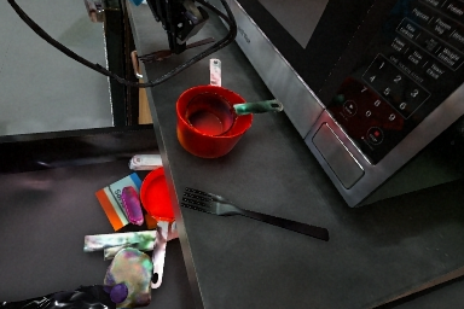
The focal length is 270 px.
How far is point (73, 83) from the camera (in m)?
1.60
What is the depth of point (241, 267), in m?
0.25
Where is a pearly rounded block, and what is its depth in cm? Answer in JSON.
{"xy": [134, 269], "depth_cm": 32.0}
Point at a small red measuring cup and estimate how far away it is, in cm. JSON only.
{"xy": [207, 121], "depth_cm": 34.3}
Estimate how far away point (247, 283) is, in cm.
24.1
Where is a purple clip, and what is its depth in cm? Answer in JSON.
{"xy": [134, 215], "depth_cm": 36.7}
